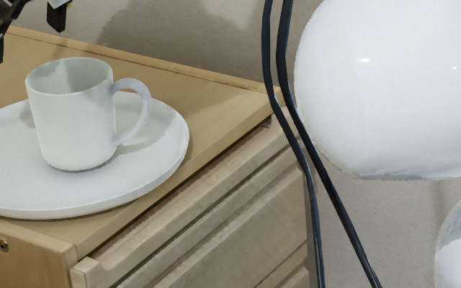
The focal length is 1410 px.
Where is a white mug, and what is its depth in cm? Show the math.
Location: (70, 106)
Edge pixels: (34, 123), (150, 94)
Size in pixels = sqrt((150 - 34)^2 + (123 - 94)^2) = 120 px
Physical size: about 12.5 cm
Distance = focal length * physical size / size in pixels = 1410 * 12.5 / 120 = 146.9 cm
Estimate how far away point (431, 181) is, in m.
1.70
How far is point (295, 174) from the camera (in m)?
1.66
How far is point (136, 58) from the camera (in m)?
1.73
